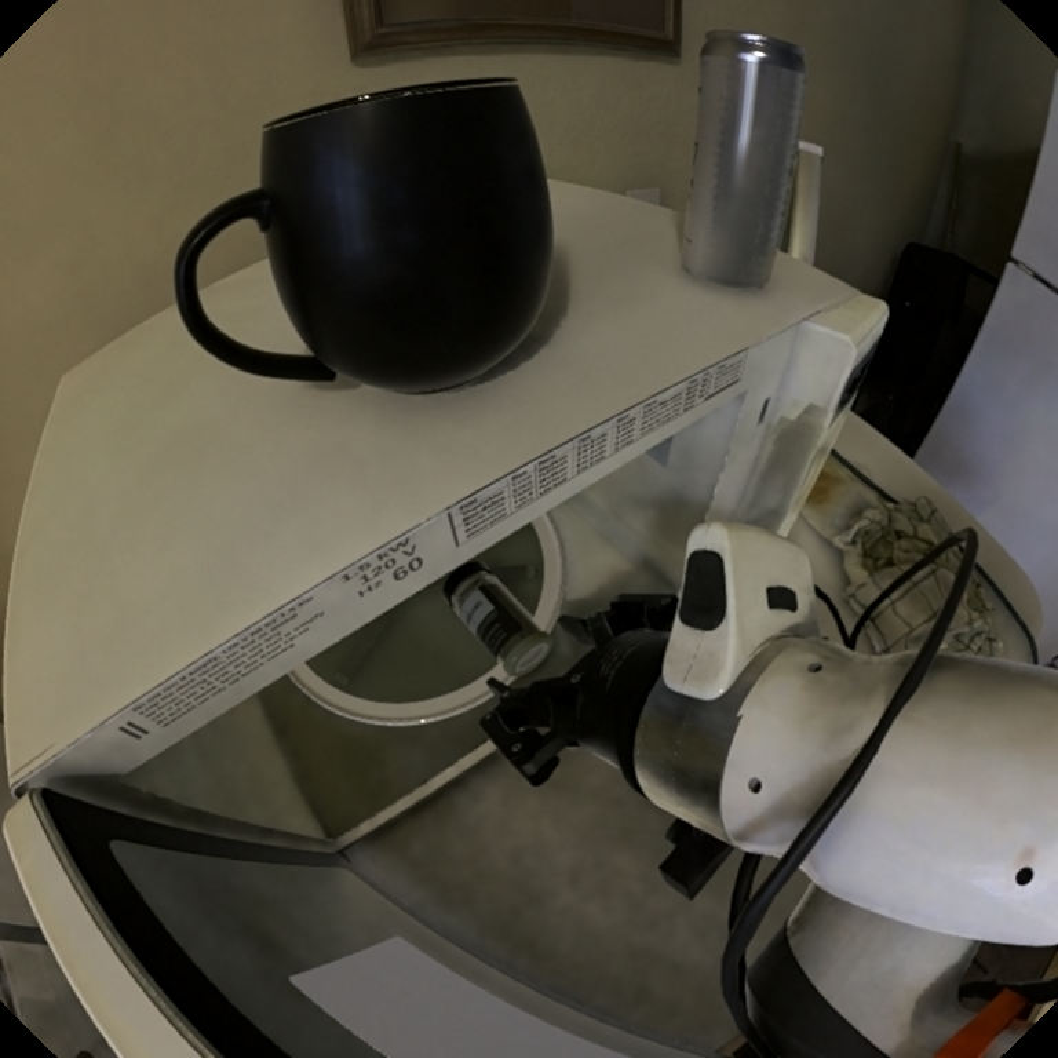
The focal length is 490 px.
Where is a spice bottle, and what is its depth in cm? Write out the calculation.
Location: (480, 598)
Edge pixels: (461, 582), (538, 665)
Span in the image = √((538 - 461)² + (665 - 582)²) = 113 px
Actual span ≈ 8.9 cm
Depth = focal length × actual span / span in the image = 490 × 8.9 / 113 = 38.6 cm
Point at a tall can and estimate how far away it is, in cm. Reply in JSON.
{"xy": [743, 200], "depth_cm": 19.9}
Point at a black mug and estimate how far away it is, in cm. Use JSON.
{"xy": [389, 226], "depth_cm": 11.0}
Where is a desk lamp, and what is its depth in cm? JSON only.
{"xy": [807, 205], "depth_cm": 43.3}
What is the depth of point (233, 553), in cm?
14.0
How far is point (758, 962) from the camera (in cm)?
13.8
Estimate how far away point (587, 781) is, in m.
0.363
